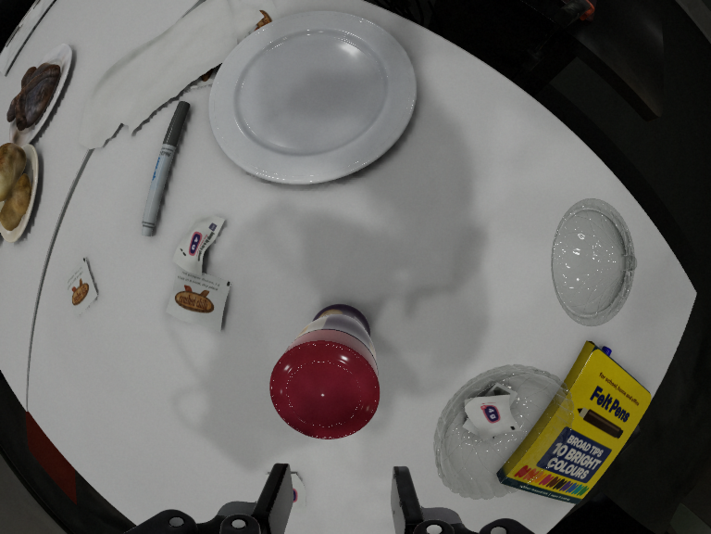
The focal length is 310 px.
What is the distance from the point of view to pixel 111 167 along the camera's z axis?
0.810 ft

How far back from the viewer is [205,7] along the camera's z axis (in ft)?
0.782

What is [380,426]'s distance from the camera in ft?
0.813

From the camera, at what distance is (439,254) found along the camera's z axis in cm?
24.4

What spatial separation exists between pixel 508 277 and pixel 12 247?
2.161 feet

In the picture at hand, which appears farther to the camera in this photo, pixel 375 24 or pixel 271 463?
pixel 271 463

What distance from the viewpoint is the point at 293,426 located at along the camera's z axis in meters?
0.127

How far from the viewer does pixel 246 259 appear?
0.246 meters

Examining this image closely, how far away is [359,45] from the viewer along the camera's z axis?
237 mm

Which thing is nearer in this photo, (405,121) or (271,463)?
(405,121)

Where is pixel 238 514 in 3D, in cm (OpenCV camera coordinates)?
(-3.6, 7.5, 6.7)

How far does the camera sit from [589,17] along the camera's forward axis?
8.37 inches

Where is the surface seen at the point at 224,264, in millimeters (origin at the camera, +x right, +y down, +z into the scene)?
(-113, -2, 247)

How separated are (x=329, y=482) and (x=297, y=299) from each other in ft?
0.614

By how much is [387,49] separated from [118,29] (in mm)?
389

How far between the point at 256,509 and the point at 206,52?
1.189 feet
